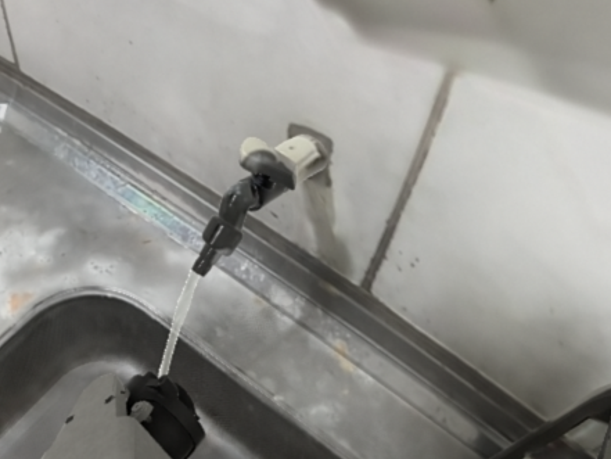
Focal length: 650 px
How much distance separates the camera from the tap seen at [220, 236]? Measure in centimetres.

approximately 43.7 centimetres

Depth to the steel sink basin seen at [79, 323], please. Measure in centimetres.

approximately 64.0 centimetres

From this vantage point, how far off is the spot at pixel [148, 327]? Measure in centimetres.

approximately 62.2 centimetres

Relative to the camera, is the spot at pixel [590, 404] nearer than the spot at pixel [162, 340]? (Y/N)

Y

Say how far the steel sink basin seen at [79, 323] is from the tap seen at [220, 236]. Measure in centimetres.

approximately 28.4 centimetres

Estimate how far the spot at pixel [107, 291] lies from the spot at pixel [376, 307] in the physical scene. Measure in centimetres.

approximately 25.8 centimetres

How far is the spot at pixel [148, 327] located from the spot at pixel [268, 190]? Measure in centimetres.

approximately 24.9 centimetres

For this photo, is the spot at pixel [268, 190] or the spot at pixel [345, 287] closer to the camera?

the spot at pixel [268, 190]

